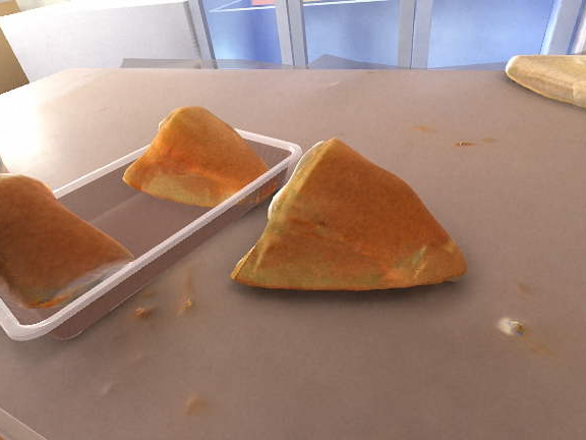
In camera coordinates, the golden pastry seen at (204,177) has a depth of twenty-seven centimetres.
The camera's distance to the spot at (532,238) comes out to twenty-two centimetres.
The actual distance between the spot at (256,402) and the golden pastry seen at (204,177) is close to sixteen centimetres.
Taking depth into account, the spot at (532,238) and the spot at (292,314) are fifteen centimetres apart.
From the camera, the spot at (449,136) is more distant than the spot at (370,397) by seventeen centimetres.
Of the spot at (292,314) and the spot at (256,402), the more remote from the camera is the spot at (292,314).
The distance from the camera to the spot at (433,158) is thirty-one centimetres.
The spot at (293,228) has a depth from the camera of eighteen centimetres.
